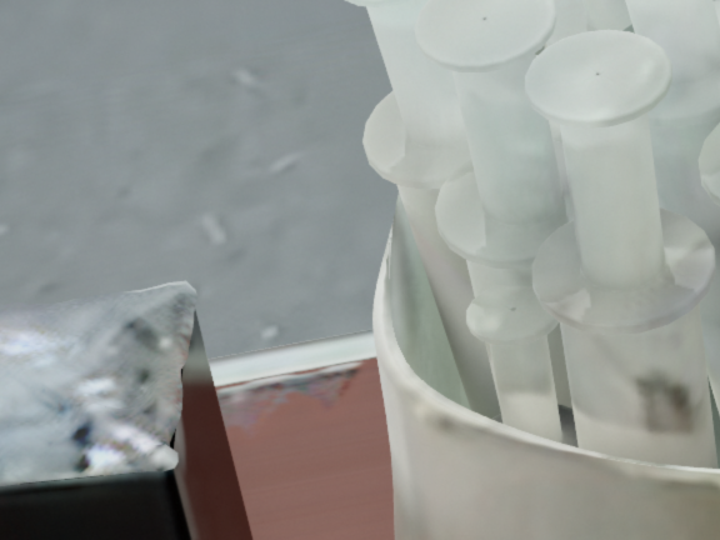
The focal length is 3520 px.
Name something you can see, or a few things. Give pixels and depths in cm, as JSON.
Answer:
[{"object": "standing syringe", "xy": [626, 303], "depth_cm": 47.7}]

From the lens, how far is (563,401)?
514mm

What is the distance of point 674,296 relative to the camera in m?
0.477

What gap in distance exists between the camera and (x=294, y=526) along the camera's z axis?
653 millimetres

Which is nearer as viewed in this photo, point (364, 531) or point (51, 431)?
point (51, 431)

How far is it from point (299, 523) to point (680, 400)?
0.176m

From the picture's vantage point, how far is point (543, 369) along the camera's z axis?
0.497 m

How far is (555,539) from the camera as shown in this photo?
1.602 feet

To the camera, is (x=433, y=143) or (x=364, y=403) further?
(x=364, y=403)

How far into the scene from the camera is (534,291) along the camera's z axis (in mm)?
484

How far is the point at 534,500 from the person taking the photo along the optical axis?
486mm

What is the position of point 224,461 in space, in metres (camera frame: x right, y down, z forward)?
(-0.021, 0.030, 0.553)

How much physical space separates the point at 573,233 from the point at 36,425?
8.7 cm

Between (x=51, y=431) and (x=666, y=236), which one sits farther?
(x=51, y=431)

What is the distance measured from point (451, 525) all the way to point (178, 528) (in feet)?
0.136

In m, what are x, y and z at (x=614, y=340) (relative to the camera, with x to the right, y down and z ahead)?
(0.035, 0.010, 0.480)

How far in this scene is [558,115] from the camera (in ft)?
1.500
